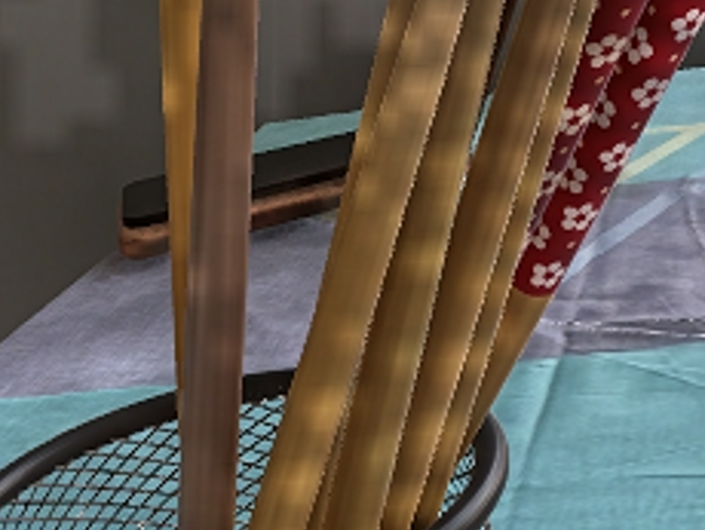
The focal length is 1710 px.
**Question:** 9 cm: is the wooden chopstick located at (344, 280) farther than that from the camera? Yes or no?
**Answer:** yes

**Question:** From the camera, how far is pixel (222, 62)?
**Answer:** Estimated at 16.7 cm.

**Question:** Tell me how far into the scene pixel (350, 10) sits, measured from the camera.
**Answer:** About 108.2 cm.

